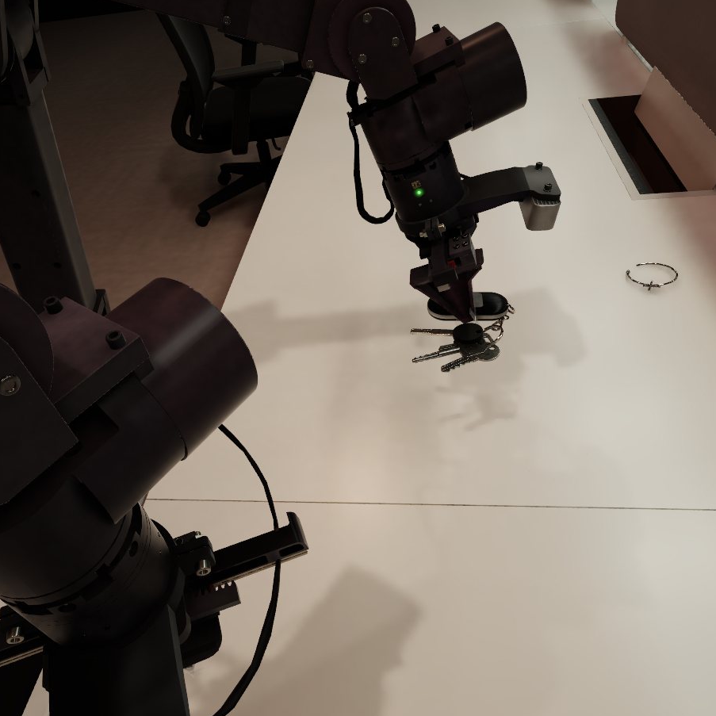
- point 420,286 depth value (centimeters): 49
- the cable hatch lid at 687,155 depth value (centimeters): 92
- point 309,221 depth value (centimeters): 90
- point 526,126 depth value (centimeters): 106
- point 93,637 depth value (centimeters): 22
- point 420,52 depth value (centimeters): 41
